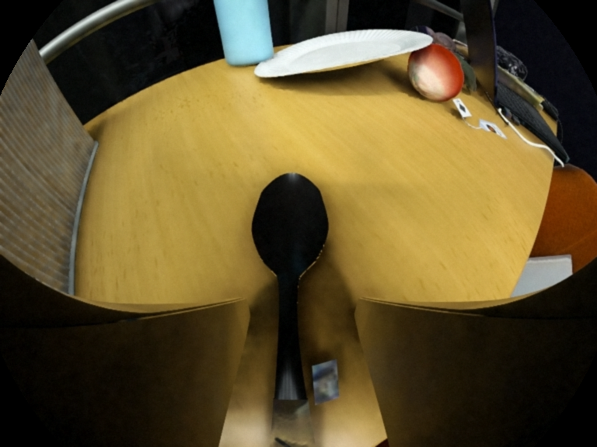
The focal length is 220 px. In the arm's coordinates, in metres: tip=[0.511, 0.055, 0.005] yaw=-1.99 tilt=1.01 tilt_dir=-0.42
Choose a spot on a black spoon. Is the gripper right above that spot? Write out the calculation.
Black spoon: at (285, 244)
Going straight down, the gripper lands at: (302, 310)
Gap right in the image ≈ -0.008 m
Gap up in the image ≈ 0.033 m
Image right, in the arm's axes = (cos(yaw), sin(yaw)) = (cos(-1.99), sin(-1.99)) = (-0.407, -0.913)
Image up, in the arm's axes = (-sin(yaw), cos(yaw)) = (0.913, -0.407)
Move = gap right × image right + gap up × image up = -0.008 × (-0.407, -0.913) + 0.033 × (0.913, -0.407) = (0.033, -0.006) m
New position = tip + move = (0.511, 0.055) + (0.033, -0.006) = (0.544, 0.049) m
Distance to move = √(0.033² + (-0.006)²) = 0.034 m
Lined up (within 0.02 m)? 0.034 ≥ 0.02, so no
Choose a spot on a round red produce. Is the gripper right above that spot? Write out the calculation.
Round red produce: at (429, 68)
Going straight down, the gripper lands at: (302, 310)
Gap right in the image ≈ 0.138 m
Gap up in the image ≈ 0.215 m
Image right, in the arm's axes = (cos(yaw), sin(yaw)) = (cos(-1.99), sin(-1.99)) = (-0.407, -0.913)
Image up, in the arm's axes = (-sin(yaw), cos(yaw)) = (0.913, -0.407)
Move = gap right × image right + gap up × image up = 0.138 × (-0.407, -0.913) + 0.215 × (0.913, -0.407) = (0.140, -0.213) m
New position = tip + move = (0.511, 0.055) + (0.140, -0.213) = (0.651, -0.158) m
Distance to move = √(0.140² + (-0.213)²) = 0.255 m
Lined up (within 0.02 m)? 0.255 ≥ 0.02, so no
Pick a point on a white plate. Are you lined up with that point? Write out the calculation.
White plate: at (344, 49)
Going straight down, the gripper lands at: (302, 310)
Gap right in the image ≈ 0.060 m
Gap up in the image ≈ 0.306 m
Image right, in the arm's axes = (cos(yaw), sin(yaw)) = (cos(-1.99), sin(-1.99)) = (-0.407, -0.913)
Image up, in the arm's axes = (-sin(yaw), cos(yaw)) = (0.913, -0.407)
Move = gap right × image right + gap up × image up = 0.060 × (-0.407, -0.913) + 0.306 × (0.913, -0.407) = (0.255, -0.179) m
New position = tip + move = (0.511, 0.055) + (0.255, -0.179) = (0.766, -0.124) m
Distance to move = √(0.255² + (-0.179)²) = 0.312 m
Lined up (within 0.02 m)? 0.312 ≥ 0.02, so no
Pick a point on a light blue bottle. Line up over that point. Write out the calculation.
Light blue bottle: at (250, 19)
Going straight down, the gripper lands at: (302, 310)
Gap right in the image ≈ -0.062 m
Gap up in the image ≈ 0.298 m
Image right, in the arm's axes = (cos(yaw), sin(yaw)) = (cos(-1.99), sin(-1.99)) = (-0.407, -0.913)
Image up, in the arm's axes = (-sin(yaw), cos(yaw)) = (0.913, -0.407)
Move = gap right × image right + gap up × image up = -0.062 × (-0.407, -0.913) + 0.298 × (0.913, -0.407) = (0.297, -0.065) m
New position = tip + move = (0.511, 0.055) + (0.297, -0.065) = (0.808, -0.010) m
Distance to move = √(0.297² + (-0.065)²) = 0.304 m
Lined up to begin with (within 0.02 m)? 0.304 ≥ 0.02, so no
